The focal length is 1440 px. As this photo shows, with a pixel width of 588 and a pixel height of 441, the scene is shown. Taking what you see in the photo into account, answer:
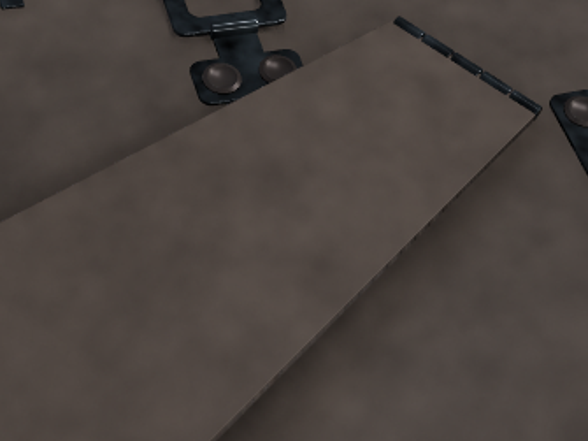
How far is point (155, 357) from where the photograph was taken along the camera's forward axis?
18.6 cm

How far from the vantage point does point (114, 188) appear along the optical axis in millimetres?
202

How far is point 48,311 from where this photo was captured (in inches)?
7.39

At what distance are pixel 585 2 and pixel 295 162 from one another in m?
0.07

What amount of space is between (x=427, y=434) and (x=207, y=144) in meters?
0.05

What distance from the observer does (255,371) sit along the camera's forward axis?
18.8 centimetres

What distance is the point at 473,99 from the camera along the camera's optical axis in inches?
8.87

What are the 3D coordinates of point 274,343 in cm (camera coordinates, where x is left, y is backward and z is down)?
(0.3, -19.1, 1.6)

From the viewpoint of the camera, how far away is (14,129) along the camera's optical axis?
0.696 ft

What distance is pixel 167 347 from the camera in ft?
0.62

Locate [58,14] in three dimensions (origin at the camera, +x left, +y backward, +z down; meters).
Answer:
(0.037, -0.226, -0.033)

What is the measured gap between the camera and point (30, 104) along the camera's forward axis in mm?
215

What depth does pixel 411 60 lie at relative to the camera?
22.8 centimetres

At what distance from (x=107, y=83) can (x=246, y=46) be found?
2.3 centimetres

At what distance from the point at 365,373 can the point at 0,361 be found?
0.163 feet

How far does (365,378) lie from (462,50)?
0.211 ft

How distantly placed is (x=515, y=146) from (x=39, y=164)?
0.07 metres

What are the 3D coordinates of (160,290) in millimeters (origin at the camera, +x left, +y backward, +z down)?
(18, -193, 9)
